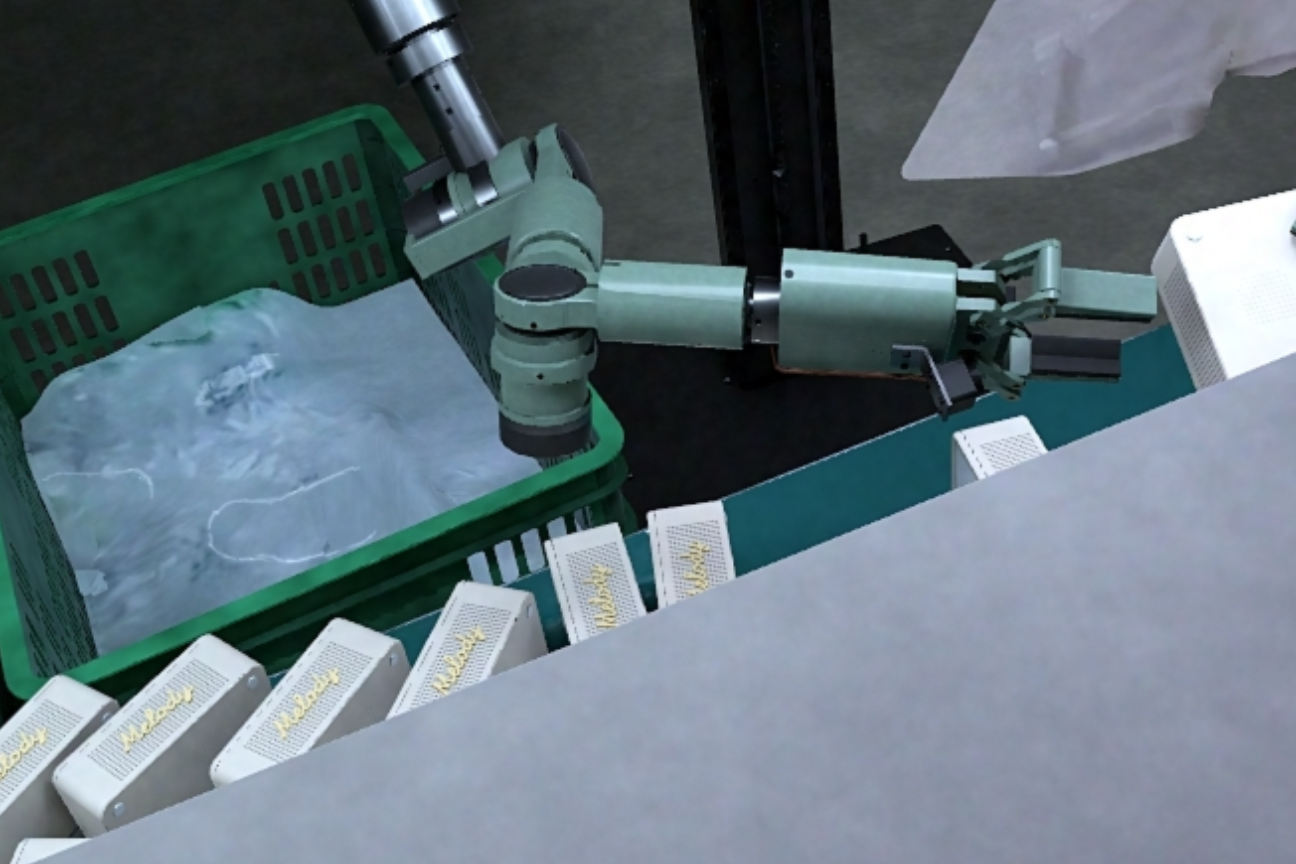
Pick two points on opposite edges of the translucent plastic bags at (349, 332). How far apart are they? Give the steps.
Real span ≈ 22.1 cm
Edges: (241, 367), (431, 307)
Span in the image = √((431 − 241)² + (367 − 307)²) = 199 px
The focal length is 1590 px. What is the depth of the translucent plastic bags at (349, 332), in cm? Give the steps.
Distance = focal length × real span / span in the image = 1590 × 22.1 / 199 = 176.6 cm
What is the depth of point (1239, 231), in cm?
86.8
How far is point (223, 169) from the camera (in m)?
1.635
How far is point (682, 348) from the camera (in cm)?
197.9
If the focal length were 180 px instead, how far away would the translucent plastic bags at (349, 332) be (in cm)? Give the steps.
Distance = focal length × real span / span in the image = 180 × 22.1 / 199 = 20.0 cm
